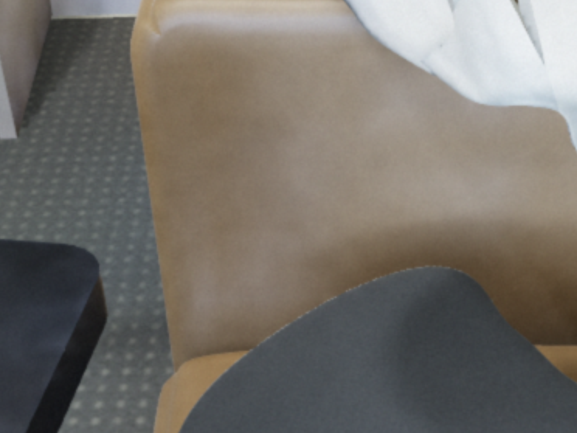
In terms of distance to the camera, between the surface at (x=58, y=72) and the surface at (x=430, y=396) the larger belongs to the surface at (x=58, y=72).
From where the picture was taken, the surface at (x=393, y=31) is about 0.72 m away.
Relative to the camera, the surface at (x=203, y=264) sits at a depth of 0.86 m.
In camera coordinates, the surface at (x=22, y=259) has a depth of 0.50 m.
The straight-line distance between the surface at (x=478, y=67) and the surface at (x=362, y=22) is 0.10 m.
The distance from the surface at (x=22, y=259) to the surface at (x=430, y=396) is 0.26 m.
